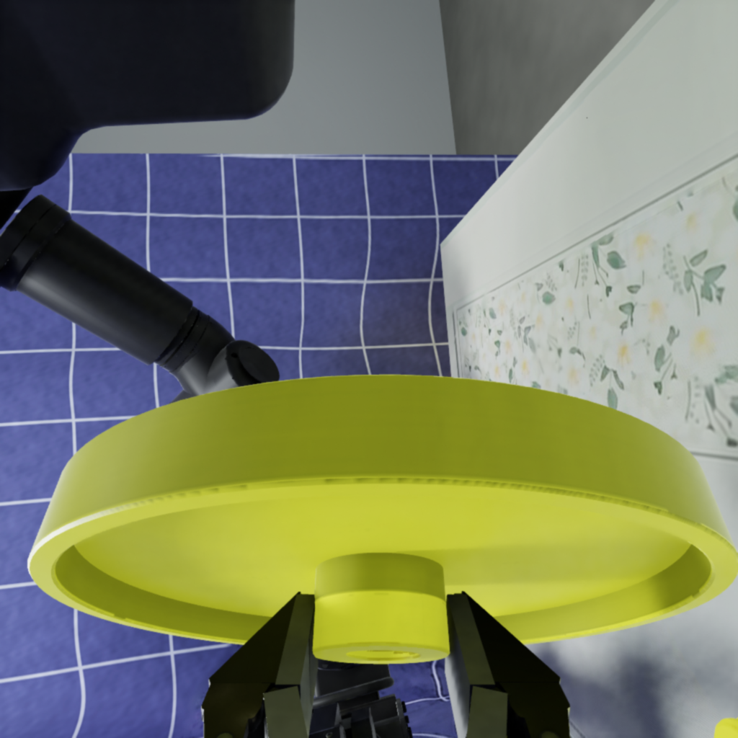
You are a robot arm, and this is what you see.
Between the spot at pixel x=30, y=692 and the spot at pixel x=36, y=411, how far is it? Use millimeters. -> 343 millimetres.
Between the yellow round plate at x=575, y=522 and the spot at pixel x=144, y=189, how far is it? Use millimeters. -> 795 millimetres.
Between the spot at pixel x=70, y=2 and the spot at pixel x=566, y=406, how far is it? Use millimeters. -> 276 millimetres.
Between the spot at pixel x=594, y=514 and the spot at pixel x=145, y=164, how far is it? Use millimeters. -> 820 millimetres.
